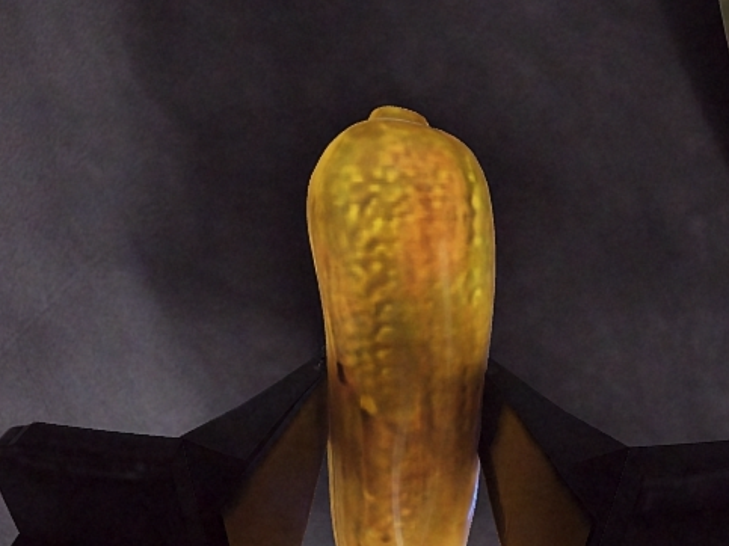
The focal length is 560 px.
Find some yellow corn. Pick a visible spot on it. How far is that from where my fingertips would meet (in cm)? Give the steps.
Where the fingertips would meet: at (402, 374), depth: about 13.6 cm
Yellow corn: at (430, 279), depth: about 10.5 cm
Forward = object depth - fingertip depth = 10.5 - 13.6 = -3.1 cm
Right of the fingertips: about 0.5 cm
Down from the fingertips: about -2.3 cm
Distance = sqrt(forward^2 + right^2 + down^2) = sqrt((-3.1)^2 + 0.5^2 + (-2.3)^2) = 3.9 cm
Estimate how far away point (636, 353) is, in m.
0.151
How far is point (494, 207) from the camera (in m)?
0.146
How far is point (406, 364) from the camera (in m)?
0.107
